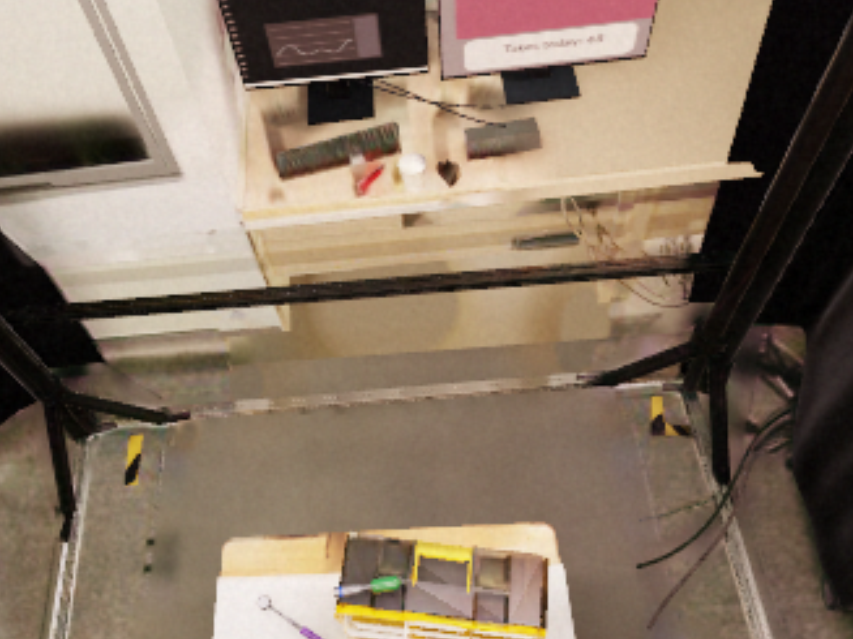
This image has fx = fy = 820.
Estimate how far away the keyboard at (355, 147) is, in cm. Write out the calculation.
Physical size: about 37.5 cm
Edges: (277, 168), (398, 137)
Size in the image = sqrt((398 - 277)^2 + (168 - 137)^2) = 125 px
Distance from the camera = focal length * physical size / size in the image = 820 * 37.5 / 125 = 246.0 cm
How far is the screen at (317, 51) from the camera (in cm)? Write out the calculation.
Physical size: about 55.7 cm
Edges: (237, 60), (427, 39)
Size in the image = sqrt((427 - 237)^2 + (60 - 39)^2) = 191 px
Distance from the camera = focal length * physical size / size in the image = 820 * 55.7 / 191 = 239.1 cm
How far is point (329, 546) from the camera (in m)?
1.990
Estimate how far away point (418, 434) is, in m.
2.753
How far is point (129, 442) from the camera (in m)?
2.873
